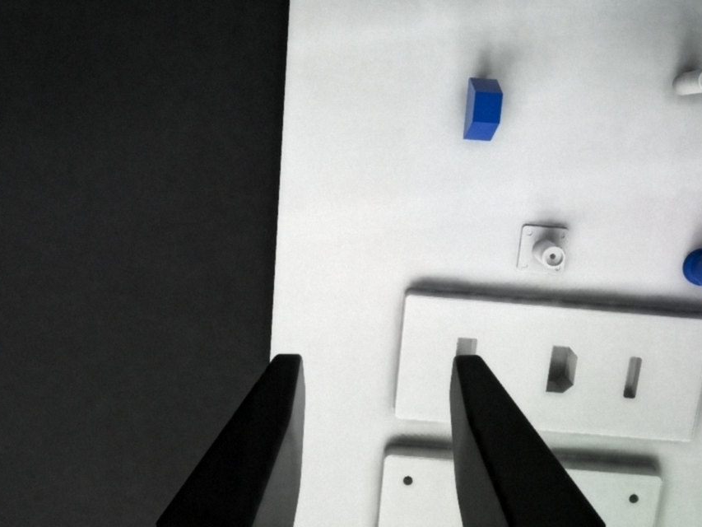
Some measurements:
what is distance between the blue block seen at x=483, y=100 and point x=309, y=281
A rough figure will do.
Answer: Approximately 9 centimetres.
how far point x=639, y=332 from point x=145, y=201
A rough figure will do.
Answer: Around 19 centimetres.
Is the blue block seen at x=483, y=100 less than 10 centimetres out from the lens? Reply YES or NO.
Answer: NO
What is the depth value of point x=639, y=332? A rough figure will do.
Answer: About 23 centimetres.
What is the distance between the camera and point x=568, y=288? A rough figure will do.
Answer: I'd say 24 centimetres.
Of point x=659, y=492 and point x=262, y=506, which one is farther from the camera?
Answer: Point x=659, y=492 is the farther one.
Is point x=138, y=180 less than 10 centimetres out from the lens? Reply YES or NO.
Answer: NO
